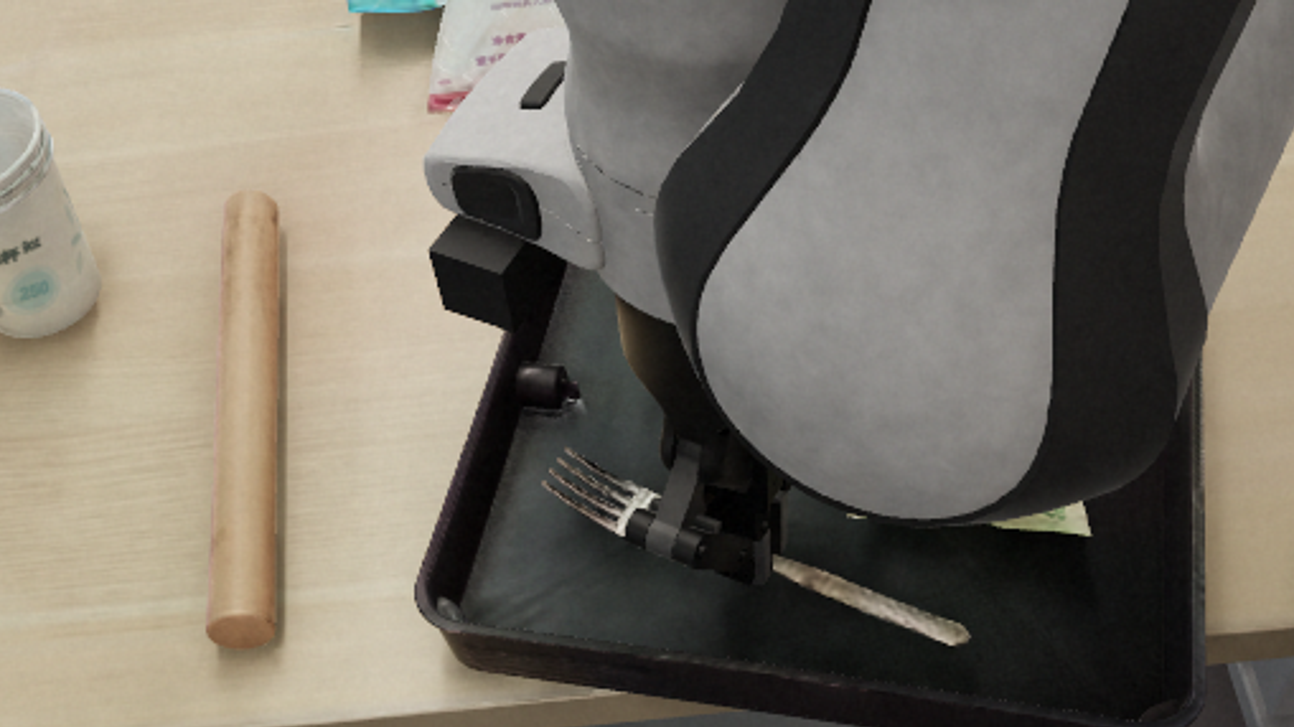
With the gripper opened to 5 centimetres, will the wooden rolling pin at [242, 560] fit between the fingers? -> yes
How long would a straight line from the wooden rolling pin at [242, 560] to the metal fork at [863, 603] be (cm)? Number only. -> 23.9
Give me the range from the camera to the metal fork at [863, 603]. Measure in cm. Number only. -> 55.2
